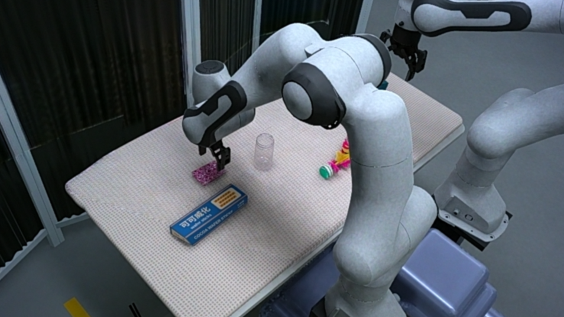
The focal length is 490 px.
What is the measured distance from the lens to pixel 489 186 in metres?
1.343

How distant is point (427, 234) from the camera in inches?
53.53

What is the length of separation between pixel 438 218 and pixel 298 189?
0.422 m

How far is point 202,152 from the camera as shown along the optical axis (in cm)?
141.6

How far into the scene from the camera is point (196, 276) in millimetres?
1234

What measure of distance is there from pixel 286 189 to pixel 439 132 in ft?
2.006

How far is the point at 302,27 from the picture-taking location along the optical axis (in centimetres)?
86.7

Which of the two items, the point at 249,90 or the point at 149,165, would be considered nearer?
the point at 249,90

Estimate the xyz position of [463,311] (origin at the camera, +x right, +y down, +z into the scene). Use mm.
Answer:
(481, 405, 1282)

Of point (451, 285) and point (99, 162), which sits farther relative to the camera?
point (99, 162)

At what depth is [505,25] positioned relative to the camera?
1.005 metres

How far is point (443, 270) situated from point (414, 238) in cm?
42.0

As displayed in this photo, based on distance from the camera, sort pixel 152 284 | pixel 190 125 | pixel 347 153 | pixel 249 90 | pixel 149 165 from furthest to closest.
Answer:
pixel 347 153
pixel 149 165
pixel 152 284
pixel 190 125
pixel 249 90

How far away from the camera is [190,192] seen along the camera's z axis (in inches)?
55.41

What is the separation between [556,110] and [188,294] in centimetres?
94.7

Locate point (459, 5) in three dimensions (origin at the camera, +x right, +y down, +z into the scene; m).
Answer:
(0.379, -0.327, 1.040)

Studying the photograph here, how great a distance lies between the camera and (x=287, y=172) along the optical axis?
1.495 meters
